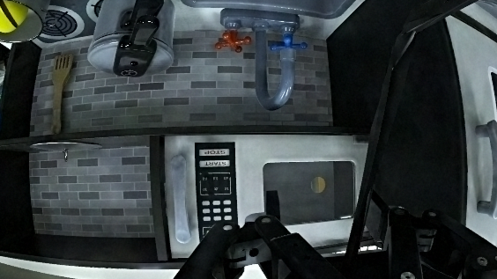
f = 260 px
gripper pushed 0.11 m where it points... still short of the fridge door at column 482, row 68? Yes or no? no
Which way is the fridge door at column 482, row 68, left or right of the gripper jaws? right
What's the approach-axis offset to pixel column 283, row 97 from the fingertips (m)? 0.169
please estimate depth for pixel column 235, row 111
Measure in m. 0.423
In camera terms, does the TCP go up or down to point at the fridge door at column 482, row 68? up
What lateral offset separates pixel column 283, row 97 from the gripper's fingertips (m)? Count right as positive. -0.018
In image terms, is pixel column 235, row 111 left of the end effector? Yes or no? yes
If I want the jaws centered on pixel column 235, row 111 vertically in the wrist view, how far up or down do I go (m)? Count up as positive. 0.036
